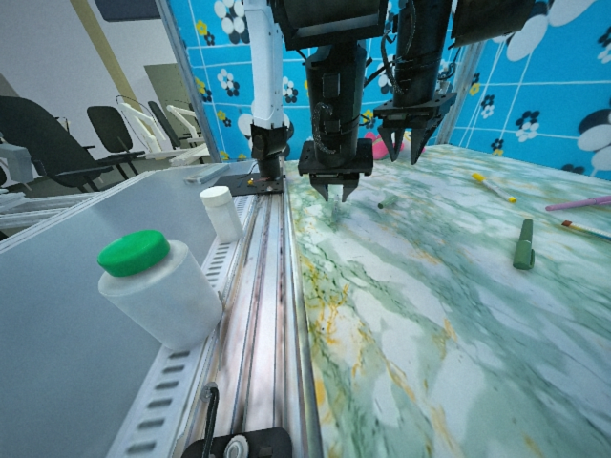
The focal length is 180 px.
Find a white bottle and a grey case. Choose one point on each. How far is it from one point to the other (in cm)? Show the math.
White bottle: at (226, 218), depth: about 27.6 cm
Grey case: at (200, 178), depth: about 54.5 cm
Gap in the image plane: about 24.3 cm
Depth gap = 54.5 - 27.6 = 26.9 cm
Total distance = sqrt(gap in the image plane^2 + depth gap^2) = sqrt(24.3^2 + 26.9^2) = 36.3 cm
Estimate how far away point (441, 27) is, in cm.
21.2
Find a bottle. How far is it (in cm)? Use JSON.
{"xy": [180, 324], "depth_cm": 15.2}
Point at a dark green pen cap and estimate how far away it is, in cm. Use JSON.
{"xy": [524, 256], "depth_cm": 21.7}
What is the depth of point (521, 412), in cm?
12.3
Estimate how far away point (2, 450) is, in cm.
12.5
